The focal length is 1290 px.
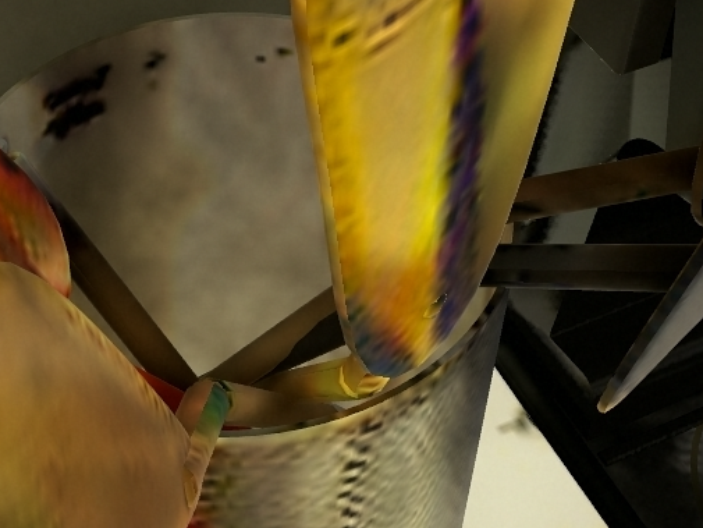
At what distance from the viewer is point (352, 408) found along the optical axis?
24.0 cm

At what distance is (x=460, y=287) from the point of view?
0.213m

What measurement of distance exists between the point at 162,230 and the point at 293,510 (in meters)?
0.129

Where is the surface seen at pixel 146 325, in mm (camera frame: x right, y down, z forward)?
(-48, 15, 304)

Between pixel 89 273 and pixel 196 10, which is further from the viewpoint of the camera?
pixel 196 10

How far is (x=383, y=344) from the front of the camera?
0.666 feet

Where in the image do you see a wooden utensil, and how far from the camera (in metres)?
[60, 431], 0.152 metres

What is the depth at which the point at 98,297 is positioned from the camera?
0.972 feet

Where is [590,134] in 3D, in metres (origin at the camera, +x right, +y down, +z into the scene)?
(0.070, -0.038, 0.379)

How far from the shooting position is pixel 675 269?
9.40 inches

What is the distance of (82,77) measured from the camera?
1.015ft

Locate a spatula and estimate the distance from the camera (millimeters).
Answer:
(426, 80), 163 millimeters

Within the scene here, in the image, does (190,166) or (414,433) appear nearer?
(414,433)

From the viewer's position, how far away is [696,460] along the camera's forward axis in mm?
424

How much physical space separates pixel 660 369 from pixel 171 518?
0.862ft

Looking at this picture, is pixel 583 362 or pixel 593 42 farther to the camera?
pixel 583 362

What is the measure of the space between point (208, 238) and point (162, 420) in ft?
0.596

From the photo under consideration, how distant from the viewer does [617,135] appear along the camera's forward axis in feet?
1.214

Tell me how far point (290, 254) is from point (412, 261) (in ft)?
0.622
